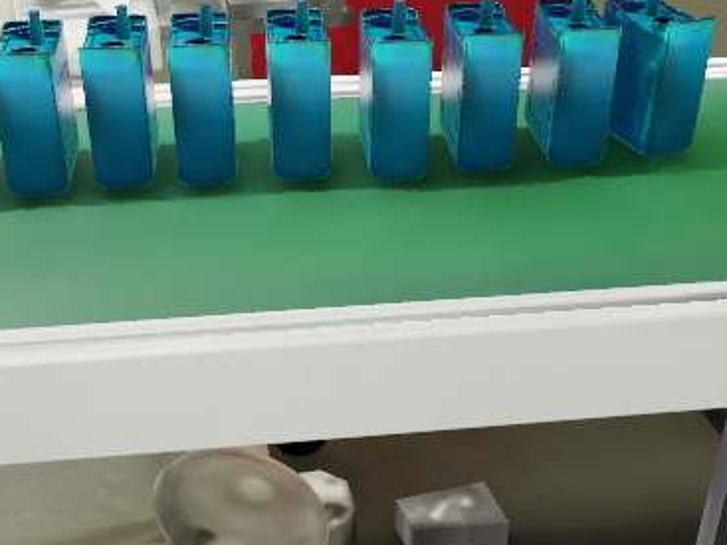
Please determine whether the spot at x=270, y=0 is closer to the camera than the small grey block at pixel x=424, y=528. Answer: Yes.
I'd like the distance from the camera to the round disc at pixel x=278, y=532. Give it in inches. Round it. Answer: Maybe 48 in.
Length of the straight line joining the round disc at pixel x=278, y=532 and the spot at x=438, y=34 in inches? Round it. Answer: 39 in or so.
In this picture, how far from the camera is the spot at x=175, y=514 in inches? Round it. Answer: Estimated at 47 in.
